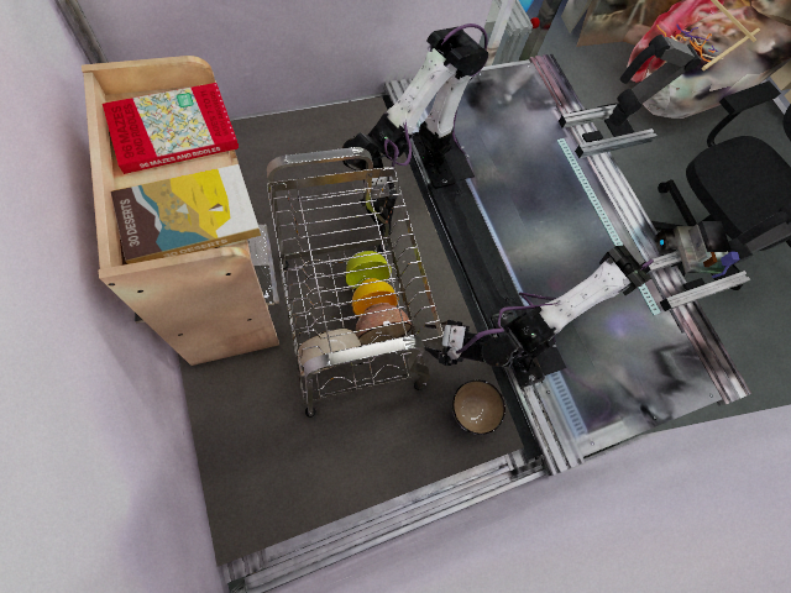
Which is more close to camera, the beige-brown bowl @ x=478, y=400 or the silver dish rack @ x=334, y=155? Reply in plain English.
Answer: Out of the beige-brown bowl @ x=478, y=400 and the silver dish rack @ x=334, y=155, closest to the camera is the silver dish rack.
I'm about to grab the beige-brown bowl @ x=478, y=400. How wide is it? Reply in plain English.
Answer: The beige-brown bowl @ x=478, y=400 is approximately 12.2 centimeters in width.
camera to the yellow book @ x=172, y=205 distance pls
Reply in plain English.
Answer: From the look of it, the yellow book @ x=172, y=205 is 76.9 centimeters from the camera.
